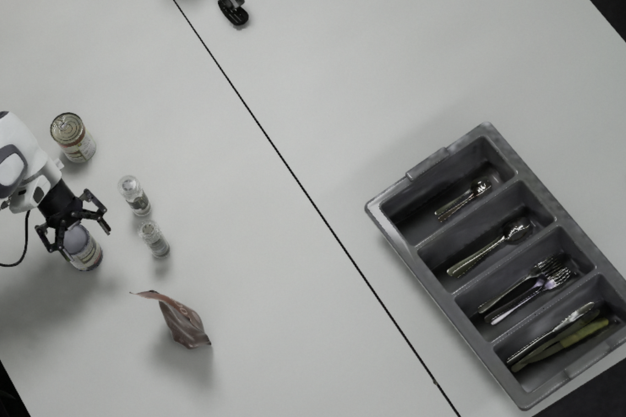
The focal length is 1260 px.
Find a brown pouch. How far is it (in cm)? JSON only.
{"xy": [182, 326], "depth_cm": 255.9}
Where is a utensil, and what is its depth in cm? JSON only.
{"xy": [591, 327], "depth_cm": 250.8}
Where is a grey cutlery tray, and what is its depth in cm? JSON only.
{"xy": [447, 173], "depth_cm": 263.7}
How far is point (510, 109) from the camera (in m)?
2.700
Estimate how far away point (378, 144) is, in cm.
272.7
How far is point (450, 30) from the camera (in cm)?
278.3
